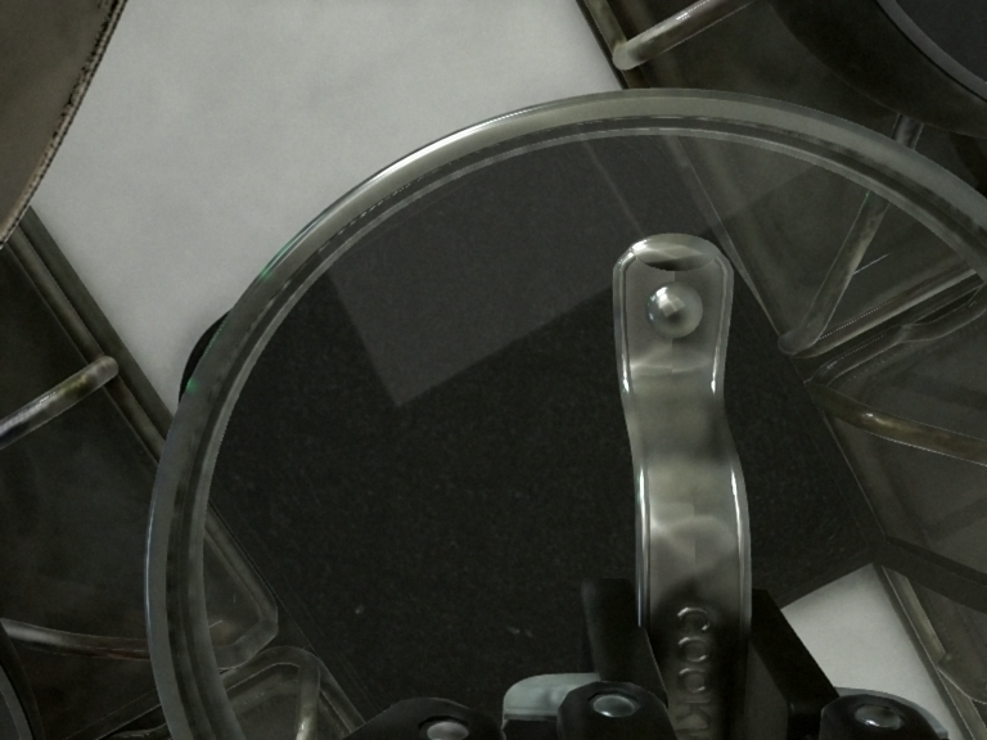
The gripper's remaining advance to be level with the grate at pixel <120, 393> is 7 inches.
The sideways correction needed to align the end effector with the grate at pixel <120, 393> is 5 inches left.
